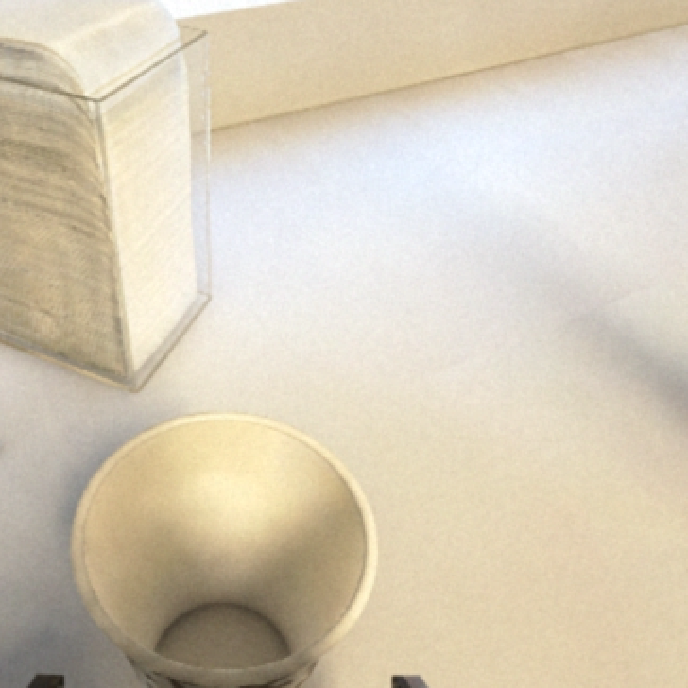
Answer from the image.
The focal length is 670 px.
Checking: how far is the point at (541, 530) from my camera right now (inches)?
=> Estimated at 13.6 in.
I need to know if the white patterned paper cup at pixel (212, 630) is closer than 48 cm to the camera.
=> Yep
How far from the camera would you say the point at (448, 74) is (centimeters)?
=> The point at (448, 74) sits about 75.6 cm away.
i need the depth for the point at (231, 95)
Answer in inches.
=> About 23.9 in.
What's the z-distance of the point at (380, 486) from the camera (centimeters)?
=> Somewhere near 35.0 cm.
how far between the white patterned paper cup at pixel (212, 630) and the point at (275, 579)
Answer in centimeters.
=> Somewhere around 3.9 cm.
